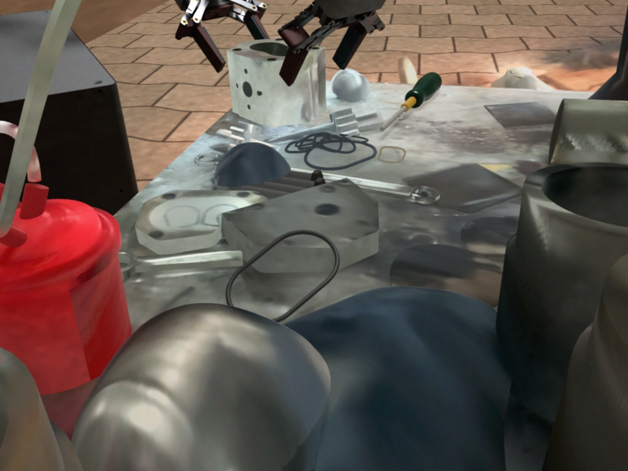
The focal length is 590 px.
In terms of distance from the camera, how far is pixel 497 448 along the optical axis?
1.000ft

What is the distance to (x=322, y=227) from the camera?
49.1cm

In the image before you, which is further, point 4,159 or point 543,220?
point 4,159

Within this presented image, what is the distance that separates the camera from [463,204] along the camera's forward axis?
0.562m

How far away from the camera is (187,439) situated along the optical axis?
27.0 centimetres

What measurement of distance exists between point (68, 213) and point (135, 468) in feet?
0.558

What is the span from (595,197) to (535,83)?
2.402ft

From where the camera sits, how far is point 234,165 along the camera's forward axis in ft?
1.964

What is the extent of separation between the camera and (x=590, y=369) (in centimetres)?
23.8

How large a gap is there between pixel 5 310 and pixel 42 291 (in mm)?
27

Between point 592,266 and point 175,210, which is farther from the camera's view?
point 175,210

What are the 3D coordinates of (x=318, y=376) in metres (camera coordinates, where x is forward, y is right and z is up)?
(0.321, 0.002, -0.076)

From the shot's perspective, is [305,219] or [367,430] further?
[305,219]

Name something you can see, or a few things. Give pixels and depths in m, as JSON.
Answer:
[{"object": "dark grey emery paper", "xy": [468, 179], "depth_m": 0.607}]

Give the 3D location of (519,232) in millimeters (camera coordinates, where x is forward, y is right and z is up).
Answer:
(335, 116, 2)

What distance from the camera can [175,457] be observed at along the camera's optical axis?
26.4 cm

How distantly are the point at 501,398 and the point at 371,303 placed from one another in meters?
0.098

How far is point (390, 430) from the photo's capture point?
29.4 cm
